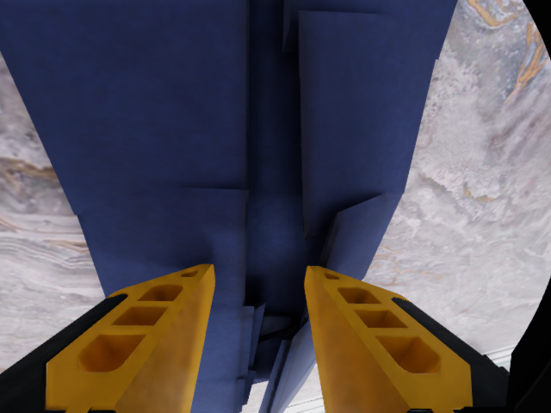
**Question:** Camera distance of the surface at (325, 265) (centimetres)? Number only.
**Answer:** 9.4

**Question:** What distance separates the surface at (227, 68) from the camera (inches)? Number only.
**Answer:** 2.7

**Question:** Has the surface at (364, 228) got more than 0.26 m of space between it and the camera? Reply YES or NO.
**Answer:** NO

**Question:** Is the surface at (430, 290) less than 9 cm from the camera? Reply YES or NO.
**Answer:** NO

